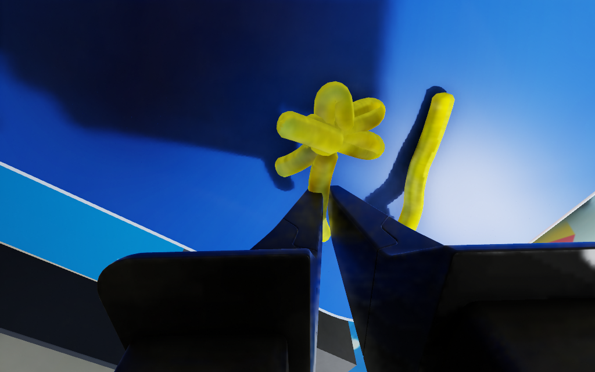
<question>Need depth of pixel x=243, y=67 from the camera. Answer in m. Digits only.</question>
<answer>0.107</answer>
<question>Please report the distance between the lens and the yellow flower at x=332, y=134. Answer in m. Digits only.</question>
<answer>0.078</answer>
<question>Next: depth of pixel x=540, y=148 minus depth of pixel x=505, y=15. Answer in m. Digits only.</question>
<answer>0.023</answer>
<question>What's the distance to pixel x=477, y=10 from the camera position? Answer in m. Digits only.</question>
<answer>0.099</answer>
